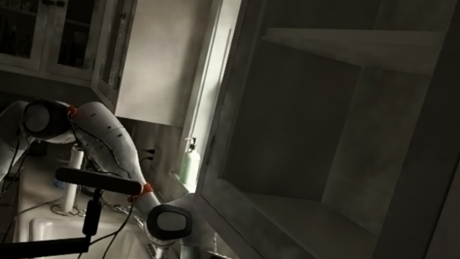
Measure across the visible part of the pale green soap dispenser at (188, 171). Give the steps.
Real size ≈ 14.8 cm
Edge pixels: (186, 184), (193, 149)
Size in the image = √((193 - 186)² + (184 - 149)²) = 36 px
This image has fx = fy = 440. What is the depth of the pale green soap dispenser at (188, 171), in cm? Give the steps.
Depth = focal length × real size / size in the image = 440 × 14.8 / 36 = 180.9 cm
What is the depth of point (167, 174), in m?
2.166
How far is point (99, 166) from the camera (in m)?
2.194
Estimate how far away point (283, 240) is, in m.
0.662
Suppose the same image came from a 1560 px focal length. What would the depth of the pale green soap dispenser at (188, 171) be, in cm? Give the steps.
Depth = focal length × real size / size in the image = 1560 × 14.8 / 36 = 641.3 cm
